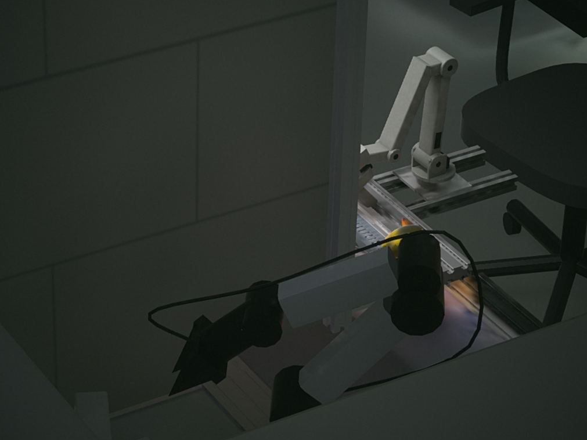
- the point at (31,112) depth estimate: 3.3 m
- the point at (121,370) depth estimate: 3.7 m
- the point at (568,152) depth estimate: 4.9 m
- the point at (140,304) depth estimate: 3.6 m
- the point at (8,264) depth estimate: 3.5 m
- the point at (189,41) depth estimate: 3.4 m
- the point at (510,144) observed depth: 5.0 m
